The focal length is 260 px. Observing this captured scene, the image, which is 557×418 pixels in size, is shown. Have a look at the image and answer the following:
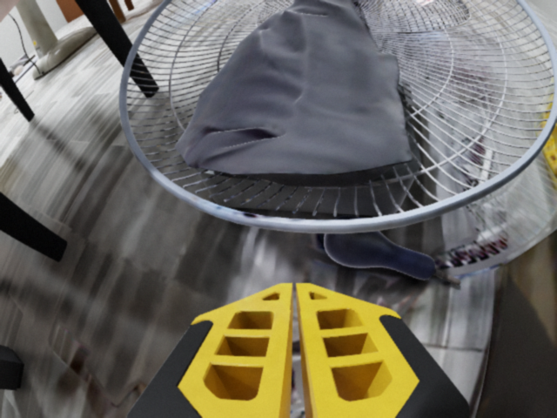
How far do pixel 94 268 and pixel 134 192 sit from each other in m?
0.097

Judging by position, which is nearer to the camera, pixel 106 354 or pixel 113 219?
pixel 106 354

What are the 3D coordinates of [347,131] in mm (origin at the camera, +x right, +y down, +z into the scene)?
(38, -43, 137)

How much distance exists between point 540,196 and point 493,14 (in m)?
0.853

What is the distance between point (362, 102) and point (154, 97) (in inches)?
13.50

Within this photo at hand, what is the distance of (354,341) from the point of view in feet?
0.185

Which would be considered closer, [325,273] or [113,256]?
[325,273]

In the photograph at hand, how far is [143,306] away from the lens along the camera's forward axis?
201 millimetres

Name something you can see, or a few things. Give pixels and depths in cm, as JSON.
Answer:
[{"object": "dark grey cloth", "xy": [293, 131], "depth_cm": 14.7}]

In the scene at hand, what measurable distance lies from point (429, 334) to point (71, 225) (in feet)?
1.291

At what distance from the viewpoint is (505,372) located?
0.365ft

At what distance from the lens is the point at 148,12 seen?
0.772 meters

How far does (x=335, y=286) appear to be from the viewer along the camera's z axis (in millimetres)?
192

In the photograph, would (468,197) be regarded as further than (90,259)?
No

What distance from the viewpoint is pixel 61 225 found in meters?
0.263

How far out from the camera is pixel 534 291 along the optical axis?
11.2 centimetres

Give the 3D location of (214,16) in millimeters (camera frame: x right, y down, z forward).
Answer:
(-166, -498, 545)

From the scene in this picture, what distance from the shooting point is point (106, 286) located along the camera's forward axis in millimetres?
214
